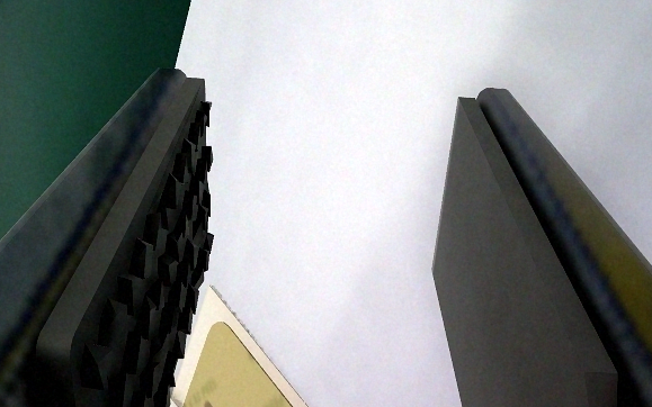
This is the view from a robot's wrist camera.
**Which is at less depth: the point at (503, 242) or the point at (632, 207)?**
the point at (503, 242)

**Checking: how far is the point at (37, 128) from my camera right now? Give it in centimeters.**
38.1 centimetres

**Distance of the point at (292, 395) relative to the point at (37, 128)? Give it in centimeters.**
28.3 centimetres

**Along the viewing direction, how far away is the point at (292, 395)? Give it in centimeters.**
15.2 centimetres

**The point at (94, 272) is how far from the point at (503, 242)? Give it in centimeters.**
3.3 centimetres

**Which of the point at (300, 227) and the point at (441, 82) is the camera farther from?**
the point at (300, 227)

**What is the distance between the point at (441, 82) and the point at (300, 227), measured point to point? Give it in centimeters.**
4.6 centimetres

